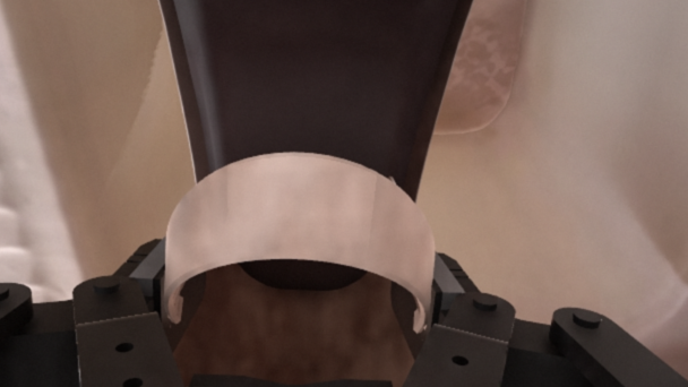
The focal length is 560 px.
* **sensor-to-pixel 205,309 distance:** 15cm
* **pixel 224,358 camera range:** 15cm
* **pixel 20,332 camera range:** 10cm
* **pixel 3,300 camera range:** 10cm
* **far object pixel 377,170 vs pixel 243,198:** pixel 377,170
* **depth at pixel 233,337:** 16cm
